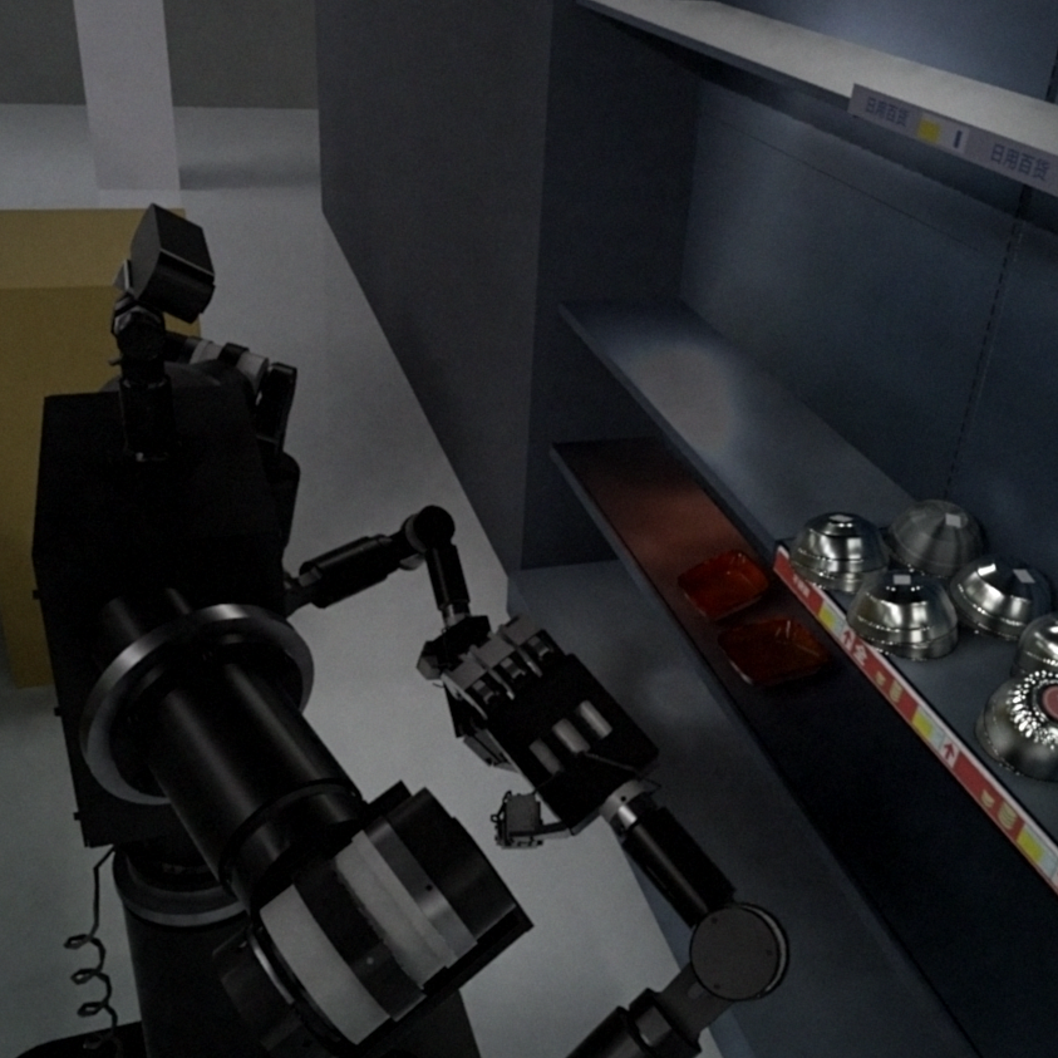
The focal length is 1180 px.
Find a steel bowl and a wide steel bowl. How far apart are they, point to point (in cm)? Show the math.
Steel bowl: at (1053, 729), depth ≈ 142.1 cm
Wide steel bowl: at (876, 605), depth ≈ 167.5 cm
Offset across the image ≈ 20.2 cm
Depth offset = 167.5 - 142.1 = 25.4 cm
Distance = √(offset across the image² + depth offset²) = √(20.2² + 25.4²) = 32.5 cm
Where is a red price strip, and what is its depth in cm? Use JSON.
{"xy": [889, 683], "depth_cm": 164.1}
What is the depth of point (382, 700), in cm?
293.1
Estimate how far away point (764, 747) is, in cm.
207.8
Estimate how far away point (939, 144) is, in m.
1.421
